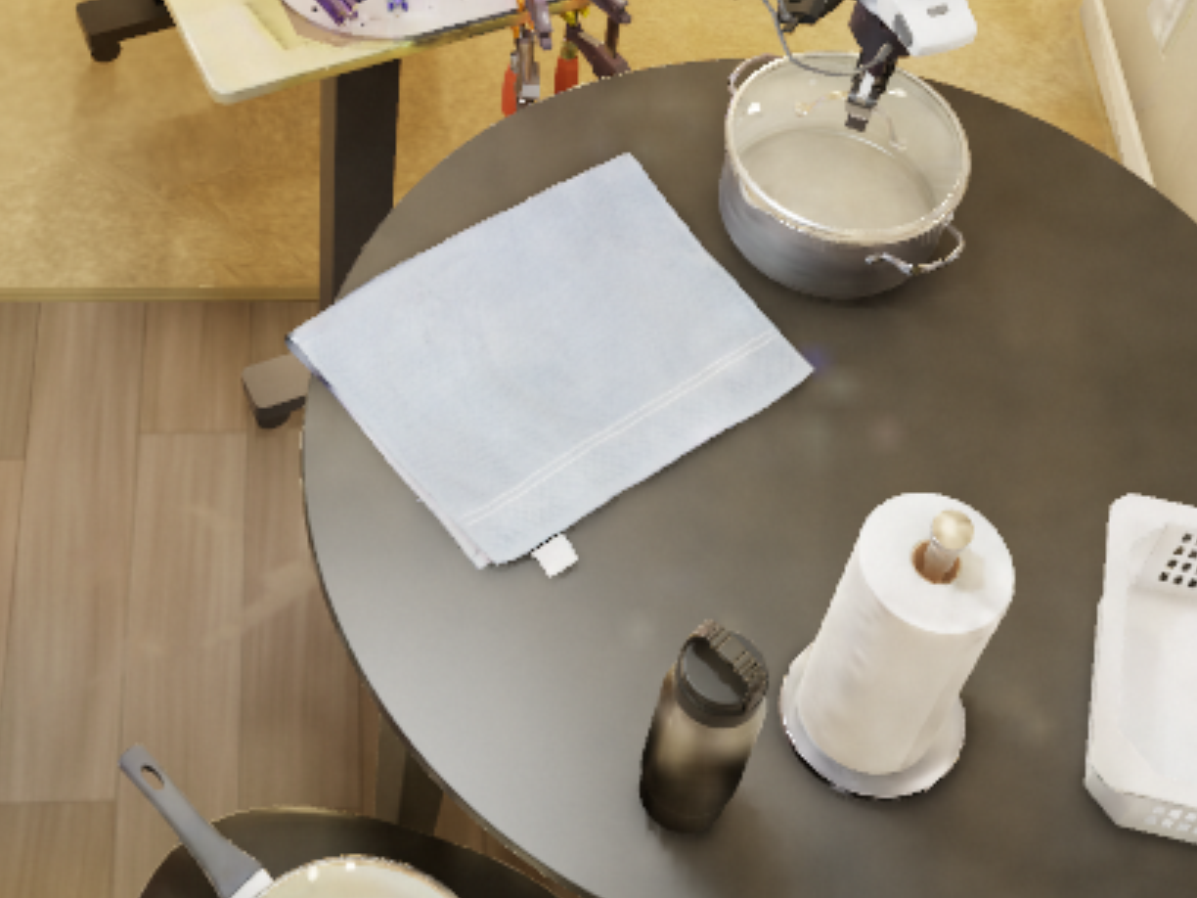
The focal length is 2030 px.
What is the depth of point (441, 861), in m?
2.03
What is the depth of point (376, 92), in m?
2.38
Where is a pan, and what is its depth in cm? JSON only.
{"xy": [221, 855], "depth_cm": 193.8}
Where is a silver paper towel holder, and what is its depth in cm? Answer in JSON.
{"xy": [837, 779], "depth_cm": 180.1}
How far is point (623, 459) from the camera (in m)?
1.98
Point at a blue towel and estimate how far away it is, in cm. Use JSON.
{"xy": [479, 388], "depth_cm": 201.1}
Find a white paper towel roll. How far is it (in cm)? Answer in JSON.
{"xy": [866, 661], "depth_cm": 165.5}
